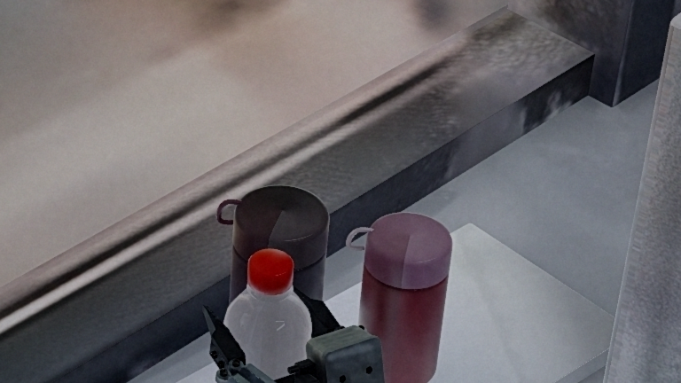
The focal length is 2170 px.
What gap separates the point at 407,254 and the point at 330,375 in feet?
0.947

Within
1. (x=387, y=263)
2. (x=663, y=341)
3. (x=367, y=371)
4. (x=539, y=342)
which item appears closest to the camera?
(x=367, y=371)

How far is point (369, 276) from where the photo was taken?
1694 millimetres

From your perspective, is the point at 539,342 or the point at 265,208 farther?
the point at 539,342

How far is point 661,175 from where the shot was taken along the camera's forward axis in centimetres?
145.2

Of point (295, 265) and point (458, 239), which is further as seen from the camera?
point (458, 239)

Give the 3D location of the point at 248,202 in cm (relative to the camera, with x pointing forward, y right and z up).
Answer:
(159.6, -6.7, -0.8)

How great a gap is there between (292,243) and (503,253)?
38.1cm

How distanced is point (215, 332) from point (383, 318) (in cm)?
24.2

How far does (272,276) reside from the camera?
1466 mm

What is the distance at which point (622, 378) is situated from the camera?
1557 millimetres

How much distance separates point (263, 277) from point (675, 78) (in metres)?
0.304

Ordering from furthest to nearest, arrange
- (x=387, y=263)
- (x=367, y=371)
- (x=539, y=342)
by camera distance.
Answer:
(x=539, y=342)
(x=387, y=263)
(x=367, y=371)

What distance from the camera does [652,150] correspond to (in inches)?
57.00

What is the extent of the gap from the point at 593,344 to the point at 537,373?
6.5 cm

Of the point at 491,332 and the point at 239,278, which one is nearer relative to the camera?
the point at 239,278

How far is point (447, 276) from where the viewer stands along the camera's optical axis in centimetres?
170.1

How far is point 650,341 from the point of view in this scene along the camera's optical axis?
1.525 m

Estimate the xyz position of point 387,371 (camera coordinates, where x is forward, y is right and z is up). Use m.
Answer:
(1.730, 0.037, -0.144)

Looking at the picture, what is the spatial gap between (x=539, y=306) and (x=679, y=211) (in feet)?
1.325

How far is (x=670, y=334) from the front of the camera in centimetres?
151.0

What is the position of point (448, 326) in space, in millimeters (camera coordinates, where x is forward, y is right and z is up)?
(1816, 90, -113)

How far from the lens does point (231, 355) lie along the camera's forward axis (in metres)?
1.476
